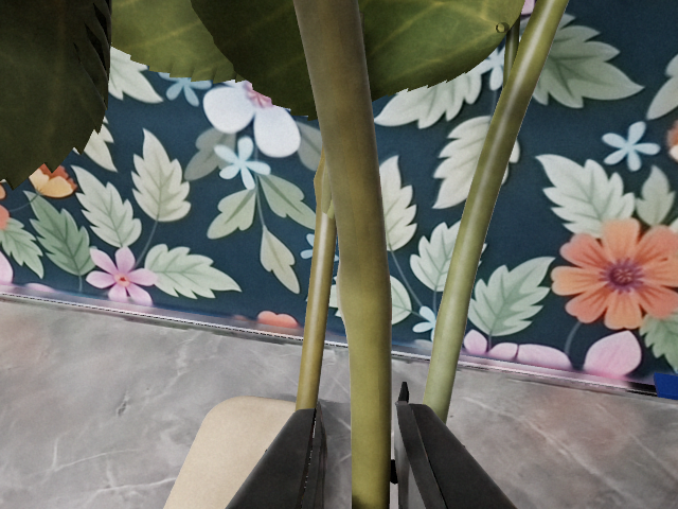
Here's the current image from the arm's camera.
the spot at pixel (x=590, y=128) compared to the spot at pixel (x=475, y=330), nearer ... the spot at pixel (x=590, y=128)
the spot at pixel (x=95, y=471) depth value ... 39.7cm
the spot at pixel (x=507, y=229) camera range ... 44.3cm
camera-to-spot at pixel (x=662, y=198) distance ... 40.8cm
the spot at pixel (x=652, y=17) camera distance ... 35.4cm
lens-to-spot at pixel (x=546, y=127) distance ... 40.0cm
